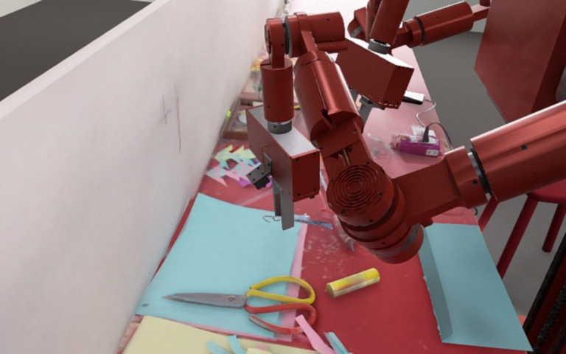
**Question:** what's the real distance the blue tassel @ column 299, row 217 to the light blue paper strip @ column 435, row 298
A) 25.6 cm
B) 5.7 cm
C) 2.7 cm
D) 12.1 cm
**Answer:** A)

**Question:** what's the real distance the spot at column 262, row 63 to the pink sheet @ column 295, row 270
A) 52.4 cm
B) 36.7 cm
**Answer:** B)

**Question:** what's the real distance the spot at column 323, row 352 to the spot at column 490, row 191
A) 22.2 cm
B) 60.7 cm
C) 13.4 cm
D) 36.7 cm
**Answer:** D)

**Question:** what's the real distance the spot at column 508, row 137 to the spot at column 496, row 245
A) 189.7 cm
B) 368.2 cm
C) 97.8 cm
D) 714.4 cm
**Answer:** A)

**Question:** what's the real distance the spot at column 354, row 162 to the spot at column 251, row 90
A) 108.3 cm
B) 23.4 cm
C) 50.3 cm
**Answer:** A)

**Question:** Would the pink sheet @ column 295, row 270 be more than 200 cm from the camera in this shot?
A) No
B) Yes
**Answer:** A)

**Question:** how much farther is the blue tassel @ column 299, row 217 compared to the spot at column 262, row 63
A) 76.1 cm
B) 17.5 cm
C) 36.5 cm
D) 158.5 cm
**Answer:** B)

